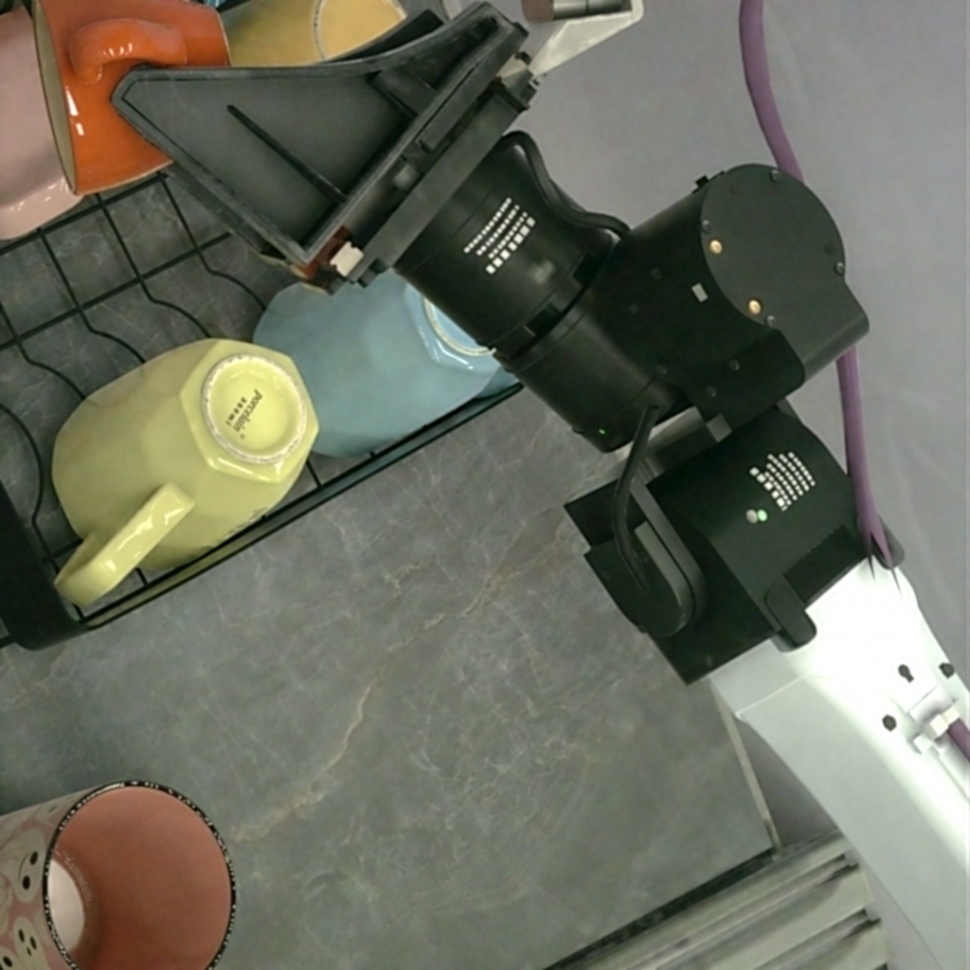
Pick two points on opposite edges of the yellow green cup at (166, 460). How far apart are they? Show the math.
Physical size ~ 8.3 cm
Edge pixels: (124, 375), (211, 549)
Size in the image = sqrt((211 - 124)**2 + (549 - 375)**2) = 195 px
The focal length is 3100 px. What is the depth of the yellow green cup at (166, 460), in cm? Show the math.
Depth = focal length * physical size / size in the image = 3100 * 8.3 / 195 = 131.9 cm
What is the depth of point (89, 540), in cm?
131.9
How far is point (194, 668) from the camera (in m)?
1.385
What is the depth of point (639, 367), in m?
1.011
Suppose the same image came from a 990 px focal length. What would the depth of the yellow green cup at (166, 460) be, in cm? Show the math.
Depth = focal length * physical size / size in the image = 990 * 8.3 / 195 = 42.1 cm
